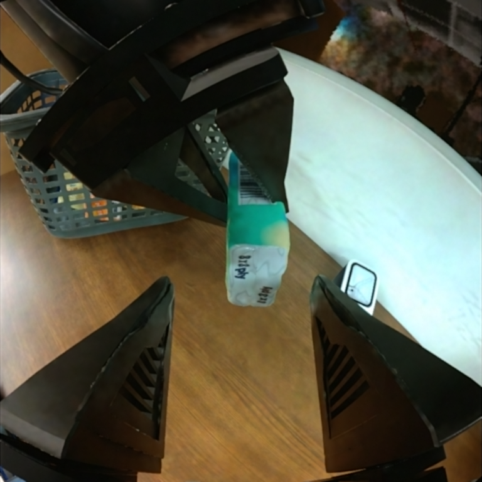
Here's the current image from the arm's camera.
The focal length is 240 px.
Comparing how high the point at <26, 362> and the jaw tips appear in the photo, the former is lower.
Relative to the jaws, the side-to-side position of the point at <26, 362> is 325 mm to the left.
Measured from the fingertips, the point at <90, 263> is 396 mm away.
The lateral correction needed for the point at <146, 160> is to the left.
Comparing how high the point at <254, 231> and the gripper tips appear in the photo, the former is higher.
